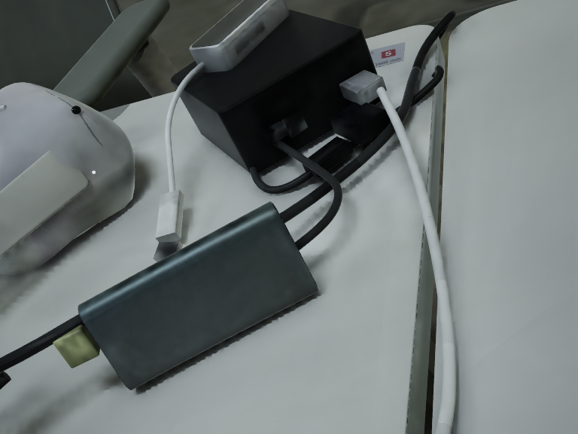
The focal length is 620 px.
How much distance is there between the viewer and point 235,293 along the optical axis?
0.29 meters

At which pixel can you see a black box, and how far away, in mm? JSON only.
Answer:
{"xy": [302, 96], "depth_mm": 393}

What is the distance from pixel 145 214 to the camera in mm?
434

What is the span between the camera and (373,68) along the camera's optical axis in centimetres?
40.4

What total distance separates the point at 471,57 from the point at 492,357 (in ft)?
0.80

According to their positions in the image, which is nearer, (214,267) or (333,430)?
(333,430)

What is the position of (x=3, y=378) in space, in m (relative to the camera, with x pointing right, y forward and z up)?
(-0.131, 0.284, -0.074)

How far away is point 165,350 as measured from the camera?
29.6 centimetres

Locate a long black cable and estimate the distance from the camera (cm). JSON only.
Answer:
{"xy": [423, 50], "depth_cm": 43.5}

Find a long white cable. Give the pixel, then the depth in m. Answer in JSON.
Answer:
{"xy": [398, 127], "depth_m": 0.348}

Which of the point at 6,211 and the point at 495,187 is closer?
the point at 495,187

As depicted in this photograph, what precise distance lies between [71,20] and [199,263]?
1.02 m

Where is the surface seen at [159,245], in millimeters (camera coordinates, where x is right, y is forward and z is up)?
(-80, 383, -17)

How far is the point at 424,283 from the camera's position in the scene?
30.0cm

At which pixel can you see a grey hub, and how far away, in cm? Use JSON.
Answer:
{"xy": [257, 262], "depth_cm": 29.3}

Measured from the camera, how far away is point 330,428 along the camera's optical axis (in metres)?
0.25

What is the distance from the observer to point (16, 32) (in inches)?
47.89

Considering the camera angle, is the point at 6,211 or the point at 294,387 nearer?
the point at 294,387

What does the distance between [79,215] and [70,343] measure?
160 mm

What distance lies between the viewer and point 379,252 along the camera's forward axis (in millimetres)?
314

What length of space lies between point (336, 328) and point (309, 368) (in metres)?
0.02
